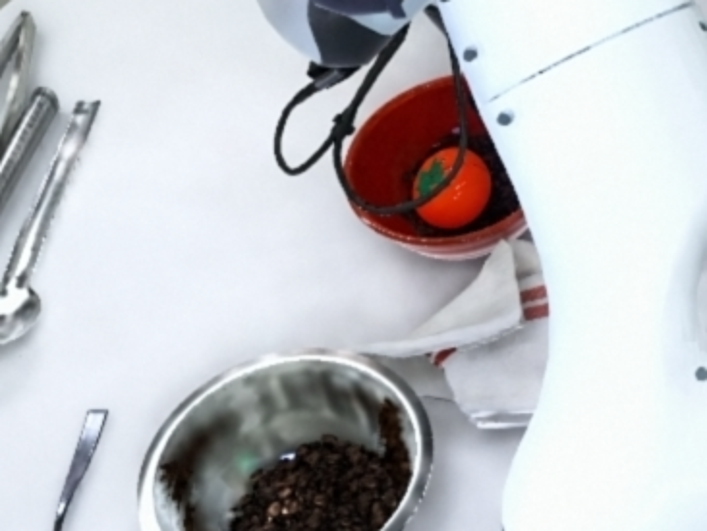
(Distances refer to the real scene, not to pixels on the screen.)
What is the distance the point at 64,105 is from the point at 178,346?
0.288 m

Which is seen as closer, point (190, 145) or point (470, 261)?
point (470, 261)

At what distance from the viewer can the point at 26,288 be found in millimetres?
2199

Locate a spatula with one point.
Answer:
(45, 101)

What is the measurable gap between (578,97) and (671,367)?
0.124 metres

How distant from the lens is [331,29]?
1.754 meters

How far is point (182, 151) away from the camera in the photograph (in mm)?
2257

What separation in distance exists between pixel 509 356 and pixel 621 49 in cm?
74.2

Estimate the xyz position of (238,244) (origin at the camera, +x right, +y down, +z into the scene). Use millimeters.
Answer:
(-85, -16, 2179)

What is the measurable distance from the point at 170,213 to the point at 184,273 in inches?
2.51

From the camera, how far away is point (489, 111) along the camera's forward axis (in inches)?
51.66

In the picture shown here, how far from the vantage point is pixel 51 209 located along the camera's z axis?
224.6 cm

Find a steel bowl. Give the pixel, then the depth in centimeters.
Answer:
(275,414), 201.2 centimeters

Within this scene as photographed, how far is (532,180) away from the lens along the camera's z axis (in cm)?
130.2

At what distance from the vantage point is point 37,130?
228.8 centimetres

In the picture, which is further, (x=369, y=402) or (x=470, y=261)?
(x=470, y=261)

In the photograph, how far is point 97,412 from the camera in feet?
6.897

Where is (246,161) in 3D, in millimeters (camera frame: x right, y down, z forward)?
(-81, -79, 2233)

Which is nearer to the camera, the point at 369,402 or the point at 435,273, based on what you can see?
the point at 369,402
